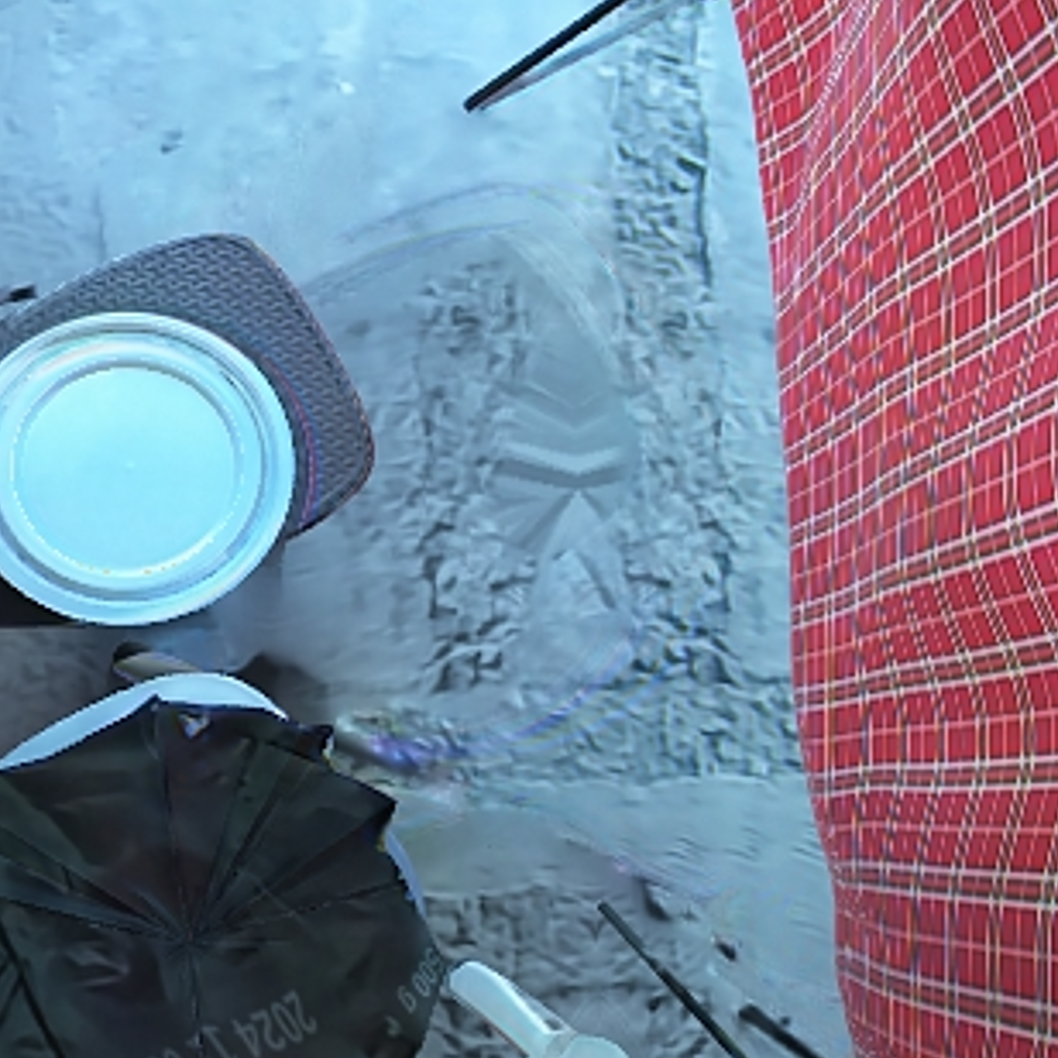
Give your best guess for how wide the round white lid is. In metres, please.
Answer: 0.25m
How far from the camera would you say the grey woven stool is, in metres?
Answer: It's about 1.59m away.
